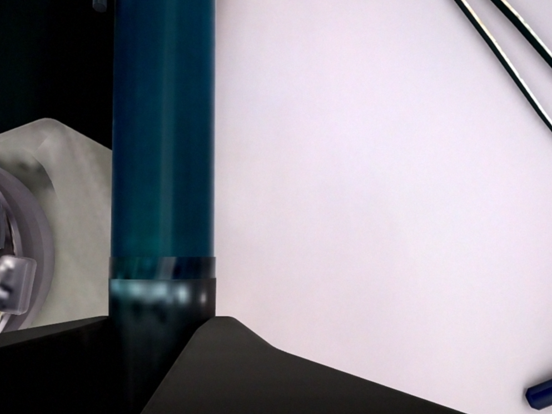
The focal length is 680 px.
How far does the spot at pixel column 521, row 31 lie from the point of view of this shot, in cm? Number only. 19.5
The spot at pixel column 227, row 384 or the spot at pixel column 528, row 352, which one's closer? spot at pixel column 227, row 384
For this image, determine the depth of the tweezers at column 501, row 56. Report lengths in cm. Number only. 19.1
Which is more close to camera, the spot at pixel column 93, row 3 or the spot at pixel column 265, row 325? spot at pixel column 93, row 3
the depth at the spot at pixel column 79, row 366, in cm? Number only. 6.6
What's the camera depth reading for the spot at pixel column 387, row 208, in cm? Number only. 19.3
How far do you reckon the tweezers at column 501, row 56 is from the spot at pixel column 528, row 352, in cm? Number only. 8.4
